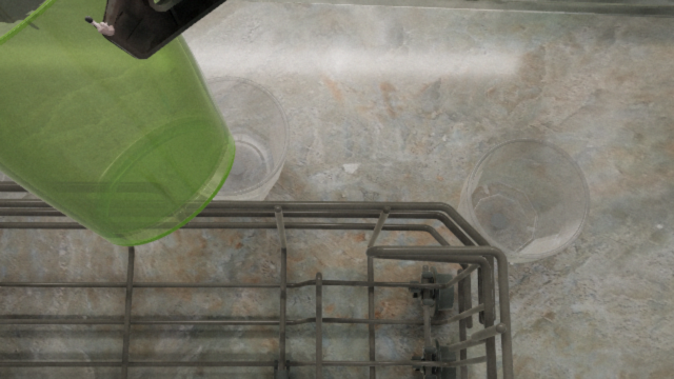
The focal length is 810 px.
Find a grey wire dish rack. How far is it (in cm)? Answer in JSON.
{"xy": [434, 295], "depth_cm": 59.1}
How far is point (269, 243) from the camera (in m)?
0.62
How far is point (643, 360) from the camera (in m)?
0.61
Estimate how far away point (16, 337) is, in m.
0.59
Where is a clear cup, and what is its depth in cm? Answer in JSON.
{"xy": [534, 199], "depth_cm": 61.8}
